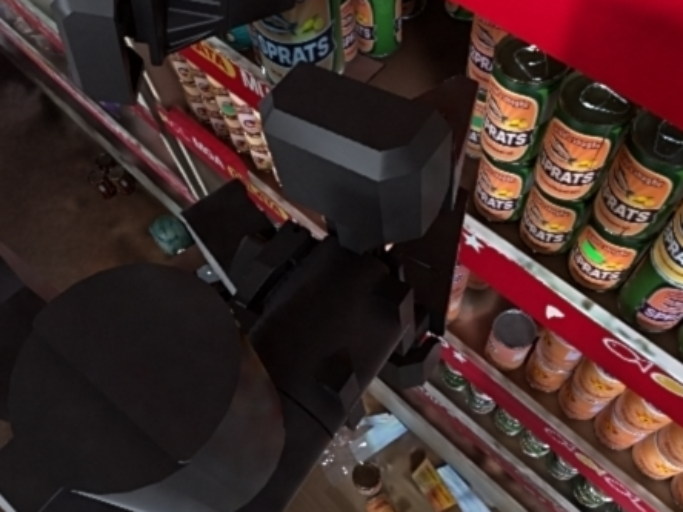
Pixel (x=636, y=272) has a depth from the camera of 477mm.
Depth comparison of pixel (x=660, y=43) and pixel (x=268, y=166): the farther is pixel (x=268, y=166).
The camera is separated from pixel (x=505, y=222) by 562mm.
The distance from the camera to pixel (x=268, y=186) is 933mm.
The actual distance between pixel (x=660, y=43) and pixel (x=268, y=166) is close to 743mm.
